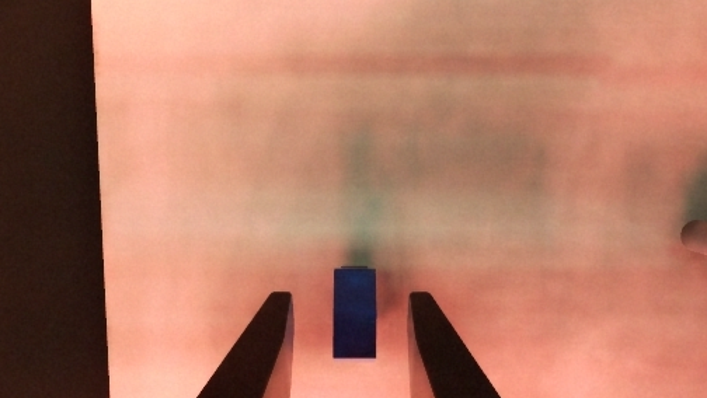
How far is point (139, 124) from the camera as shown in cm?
15.7

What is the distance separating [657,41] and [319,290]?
0.100 m

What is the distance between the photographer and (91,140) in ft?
0.538

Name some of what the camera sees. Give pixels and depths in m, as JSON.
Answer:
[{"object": "small blue block", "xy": [359, 303], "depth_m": 0.136}]

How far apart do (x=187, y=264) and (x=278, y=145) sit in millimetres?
36

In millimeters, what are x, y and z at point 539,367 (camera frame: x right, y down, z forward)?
(46, 41, 162)

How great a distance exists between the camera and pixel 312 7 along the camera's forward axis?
0.508 feet

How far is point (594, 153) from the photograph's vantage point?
0.518 feet

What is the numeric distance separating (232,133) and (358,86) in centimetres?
3.2

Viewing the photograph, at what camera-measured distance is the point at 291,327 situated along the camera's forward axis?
0.130 meters

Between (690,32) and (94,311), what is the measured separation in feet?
0.526

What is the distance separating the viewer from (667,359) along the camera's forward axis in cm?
16.2

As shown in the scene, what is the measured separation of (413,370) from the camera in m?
0.124

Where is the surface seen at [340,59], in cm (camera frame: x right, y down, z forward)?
(-0.3, -3.3, 15.6)

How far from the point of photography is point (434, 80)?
0.513ft
